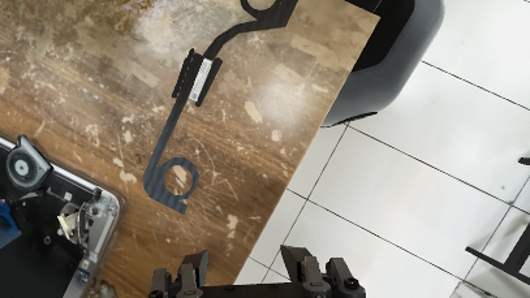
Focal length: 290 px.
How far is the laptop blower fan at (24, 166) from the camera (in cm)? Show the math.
True size ≈ 5.4 cm
Edges: (9, 151), (42, 184)
Size in the image = √((42 − 9)² + (184 − 151)²) = 47 px
Depth = focal length × true size ÷ size in the image = 290 × 5.4 ÷ 47 = 33.3 cm
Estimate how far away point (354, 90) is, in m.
0.749
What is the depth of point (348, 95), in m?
0.753
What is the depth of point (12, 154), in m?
0.327
